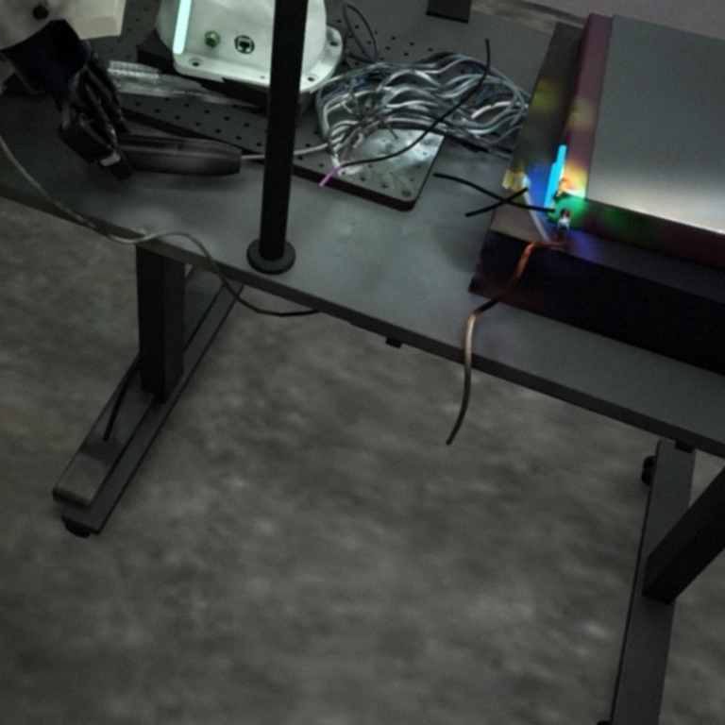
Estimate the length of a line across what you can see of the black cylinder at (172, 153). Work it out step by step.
Real span ≈ 3.8 cm
Edge pixels: (169, 174), (175, 137)
Span in pixels = √((175 - 169)² + (174 - 137)²) = 37 px
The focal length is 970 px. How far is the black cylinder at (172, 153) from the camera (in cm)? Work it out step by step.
Depth = focal length · real span / span in pixels = 970 · 3.8 / 37 = 99.6 cm
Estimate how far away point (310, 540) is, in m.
1.718
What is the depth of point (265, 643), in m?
1.590
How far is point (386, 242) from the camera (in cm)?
105.1
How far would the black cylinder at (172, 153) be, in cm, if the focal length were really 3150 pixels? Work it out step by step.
Depth = focal length · real span / span in pixels = 3150 · 3.8 / 37 = 323.5 cm
